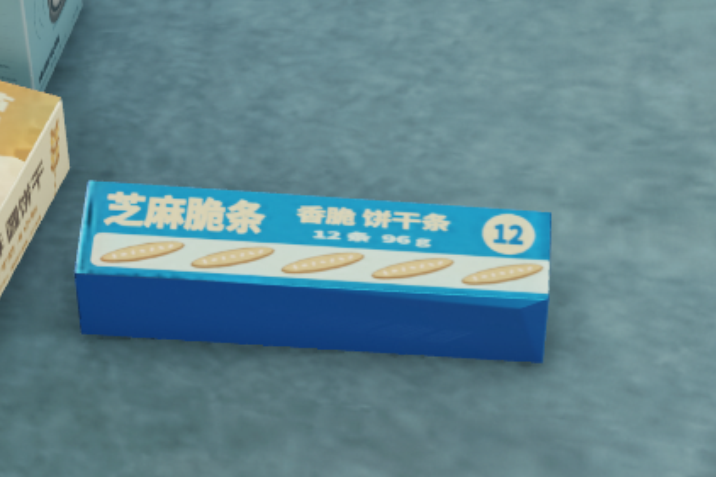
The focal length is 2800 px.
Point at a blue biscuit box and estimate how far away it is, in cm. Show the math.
Location: (382, 262)
Edges: (76, 256), (549, 288)
Span in pixels = √((549 − 76)² + (288 − 256)²) = 474 px
Physical span ≈ 20.7 cm
Distance from the camera = focal length × physical span / span in pixels = 2800 × 20.7 / 474 = 122.3 cm
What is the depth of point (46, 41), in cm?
133.2
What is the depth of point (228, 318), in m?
1.239
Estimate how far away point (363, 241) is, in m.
1.229
